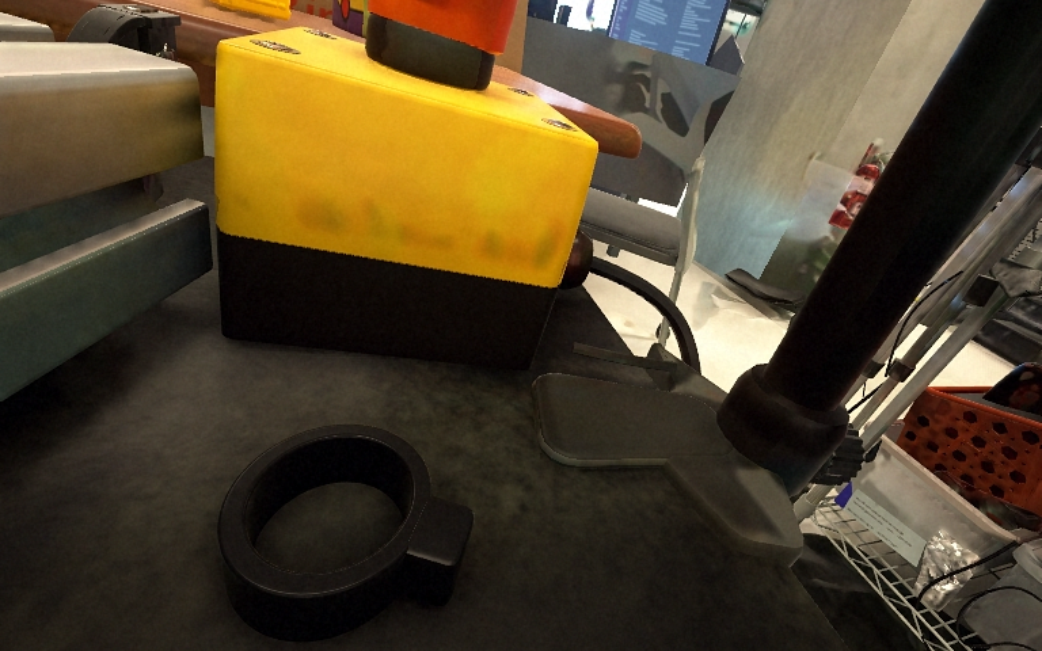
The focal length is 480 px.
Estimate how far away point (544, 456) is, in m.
0.099
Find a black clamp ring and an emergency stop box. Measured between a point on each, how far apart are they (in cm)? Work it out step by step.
Black clamp ring: pixel (350, 449), depth ≈ 7.7 cm
Emergency stop box: pixel (390, 225), depth ≈ 9.5 cm
Difference in the image plane ≈ 4.0 cm
Depth difference = 9.5 - 7.7 = 1.8 cm
Total distance = sqrt(difference in the image plane^2 + depth difference^2) = sqrt(4.0^2 + 1.8^2) = 4.4 cm
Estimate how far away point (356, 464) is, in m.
0.079
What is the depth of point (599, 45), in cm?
82.3
